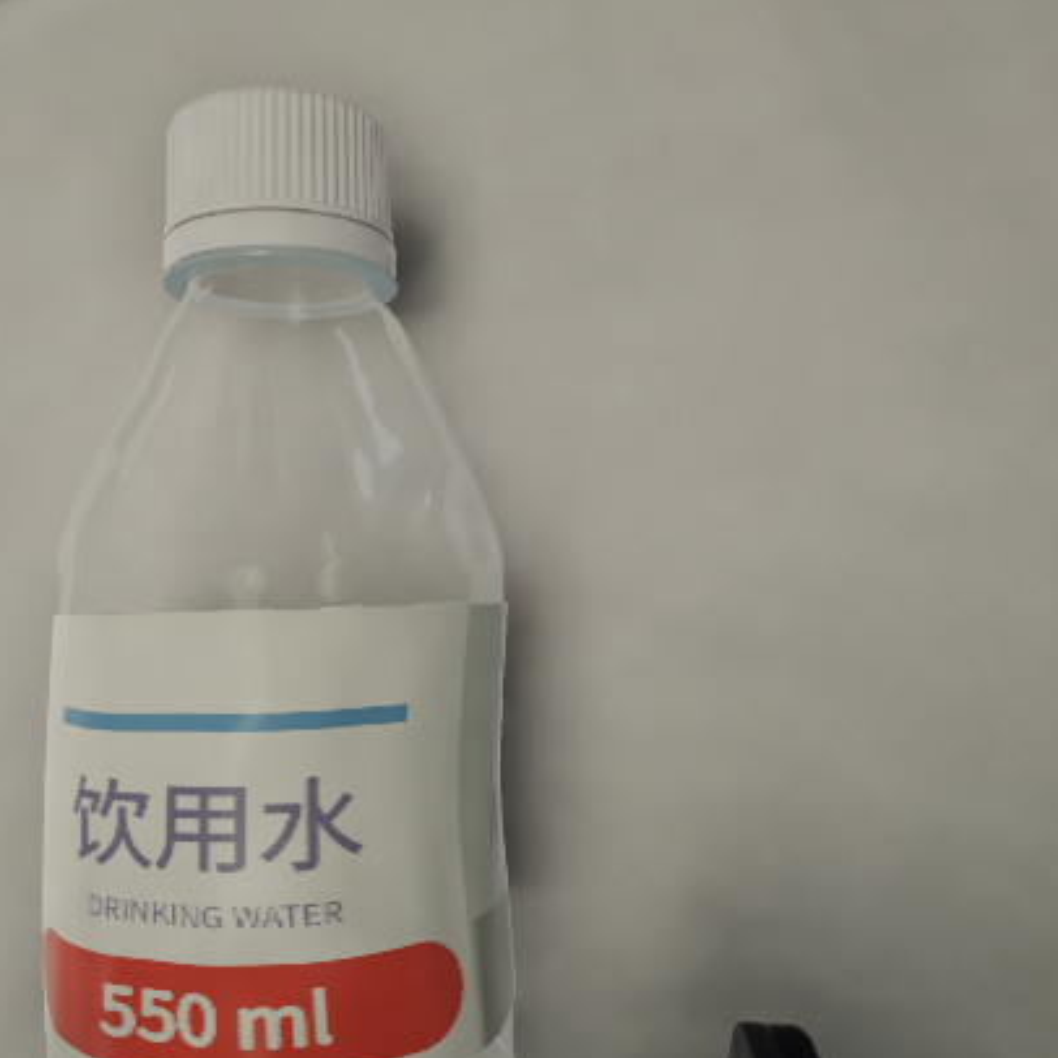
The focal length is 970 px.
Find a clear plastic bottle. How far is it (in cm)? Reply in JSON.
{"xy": [290, 710], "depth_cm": 10.4}
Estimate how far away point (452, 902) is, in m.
0.11
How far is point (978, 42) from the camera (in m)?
0.16
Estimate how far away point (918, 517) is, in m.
0.17
